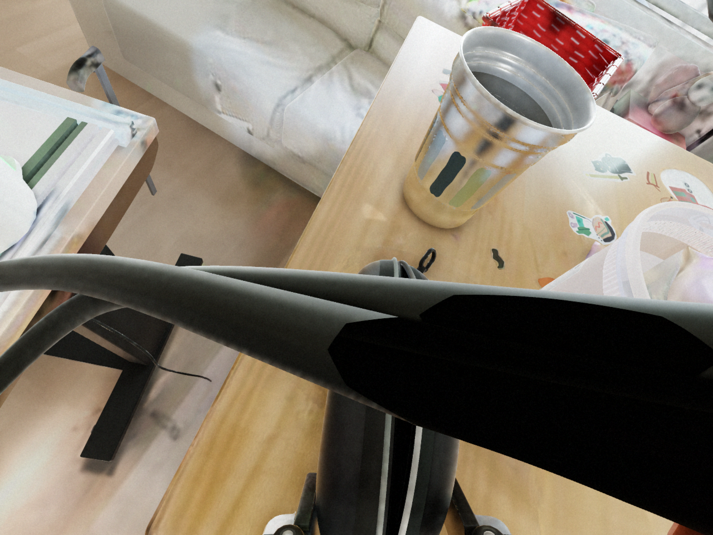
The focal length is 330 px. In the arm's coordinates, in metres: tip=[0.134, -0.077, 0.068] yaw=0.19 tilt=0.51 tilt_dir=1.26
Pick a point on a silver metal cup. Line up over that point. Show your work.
Silver metal cup: pixel (489, 137)
Going straight down, the gripper lands at: (375, 483)
Gap right in the picture ≈ 0.051 m
Gap up in the picture ≈ 0.186 m
Picture right, in the arm's axes = (cos(yaw), sin(yaw)) = (cos(0.19), sin(0.19)) = (0.982, 0.189)
Picture up, in the arm's axes = (-sin(yaw), cos(yaw)) = (-0.189, 0.982)
Move = gap right × picture right + gap up × picture up = 0.051 × (0.982, 0.189) + 0.186 × (-0.189, 0.982) = (0.015, 0.192) m
Goal = tip + move = (0.134, -0.077) + (0.015, 0.192) = (0.149, 0.115) m
Length of the move = √(0.015² + 0.192²) = 0.193 m
Already lined up (within 0.02 m)? 0.193 ≥ 0.02, so no
